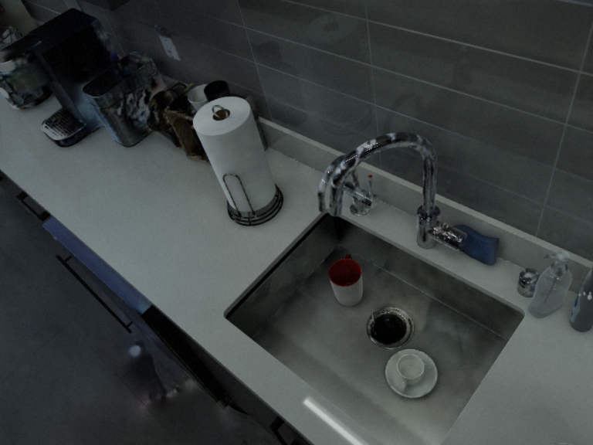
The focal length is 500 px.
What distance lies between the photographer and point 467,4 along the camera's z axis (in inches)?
31.79

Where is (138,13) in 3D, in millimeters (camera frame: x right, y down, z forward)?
(-509, -674, 1608)

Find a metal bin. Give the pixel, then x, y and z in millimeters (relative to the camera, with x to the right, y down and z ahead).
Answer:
(124, 123), at (-575, -332, 1668)

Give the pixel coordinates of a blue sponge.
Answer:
(489, 249)

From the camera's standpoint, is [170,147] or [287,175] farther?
[170,147]

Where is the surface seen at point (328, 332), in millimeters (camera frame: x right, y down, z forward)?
(85, 292, 1321)

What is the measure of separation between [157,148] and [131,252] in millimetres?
440

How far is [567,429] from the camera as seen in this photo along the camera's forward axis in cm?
91.4

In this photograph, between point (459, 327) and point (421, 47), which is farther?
point (459, 327)

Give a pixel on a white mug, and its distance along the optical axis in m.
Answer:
(344, 293), 1.299 m

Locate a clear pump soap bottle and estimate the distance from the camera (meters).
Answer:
(543,307), 1.026 meters

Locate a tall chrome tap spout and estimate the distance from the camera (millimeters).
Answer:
(378,144), 941 millimeters

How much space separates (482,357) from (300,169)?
71.2 centimetres

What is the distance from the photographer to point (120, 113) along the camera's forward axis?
164.2cm

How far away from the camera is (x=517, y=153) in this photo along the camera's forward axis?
94.5 centimetres

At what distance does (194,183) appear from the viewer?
1.547 meters

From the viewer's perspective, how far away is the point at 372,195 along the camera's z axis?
1257 mm

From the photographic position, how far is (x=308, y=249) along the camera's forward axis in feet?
4.533

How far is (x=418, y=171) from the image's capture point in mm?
1184

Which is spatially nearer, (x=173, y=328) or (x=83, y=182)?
(x=173, y=328)

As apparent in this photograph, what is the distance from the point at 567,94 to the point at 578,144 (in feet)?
0.316

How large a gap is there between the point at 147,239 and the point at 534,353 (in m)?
1.028
